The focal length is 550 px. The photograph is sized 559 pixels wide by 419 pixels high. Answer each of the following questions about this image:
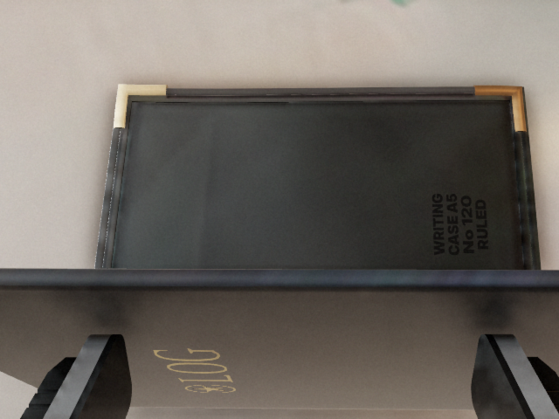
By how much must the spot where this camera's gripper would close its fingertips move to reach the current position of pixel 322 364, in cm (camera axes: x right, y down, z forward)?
(0.7, 1.1, 2.4)

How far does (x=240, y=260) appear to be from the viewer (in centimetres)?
26.6

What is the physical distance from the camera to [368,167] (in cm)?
27.6

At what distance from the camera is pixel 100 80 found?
304 millimetres

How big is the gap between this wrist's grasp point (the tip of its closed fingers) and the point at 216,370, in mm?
45

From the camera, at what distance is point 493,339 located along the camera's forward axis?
0.123 meters

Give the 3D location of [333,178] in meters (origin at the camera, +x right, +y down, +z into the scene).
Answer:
(0.027, -0.016, 0.276)

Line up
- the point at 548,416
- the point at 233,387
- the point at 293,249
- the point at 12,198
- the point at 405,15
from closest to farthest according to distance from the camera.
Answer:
the point at 548,416
the point at 233,387
the point at 293,249
the point at 12,198
the point at 405,15

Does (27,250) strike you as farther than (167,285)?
Yes

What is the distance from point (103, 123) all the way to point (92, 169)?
0.027m

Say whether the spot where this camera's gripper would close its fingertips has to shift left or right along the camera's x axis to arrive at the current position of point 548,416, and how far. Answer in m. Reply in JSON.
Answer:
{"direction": "right", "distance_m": 0.046}

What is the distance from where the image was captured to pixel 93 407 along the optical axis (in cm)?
11.3

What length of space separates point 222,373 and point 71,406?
0.073 m

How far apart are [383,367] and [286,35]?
0.205m

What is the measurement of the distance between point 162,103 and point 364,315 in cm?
20.3

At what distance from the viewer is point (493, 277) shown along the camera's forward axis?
10.6 centimetres

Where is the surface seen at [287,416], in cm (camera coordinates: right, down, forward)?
(0.4, 9.7, 25.4)

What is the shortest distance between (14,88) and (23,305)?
0.728 ft

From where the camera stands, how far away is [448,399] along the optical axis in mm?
211

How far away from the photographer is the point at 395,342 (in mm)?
141

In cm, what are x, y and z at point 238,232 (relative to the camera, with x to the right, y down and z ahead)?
(-2.0, 1.1, 27.0)

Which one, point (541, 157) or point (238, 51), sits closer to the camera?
point (541, 157)

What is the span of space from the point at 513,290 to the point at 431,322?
0.024 meters

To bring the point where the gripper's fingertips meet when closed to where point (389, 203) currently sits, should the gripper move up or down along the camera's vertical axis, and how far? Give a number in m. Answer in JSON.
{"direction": "up", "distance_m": 0.038}

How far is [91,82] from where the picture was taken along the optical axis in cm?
30.4

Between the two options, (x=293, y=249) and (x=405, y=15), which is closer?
(x=293, y=249)

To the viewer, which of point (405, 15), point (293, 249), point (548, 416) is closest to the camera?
point (548, 416)
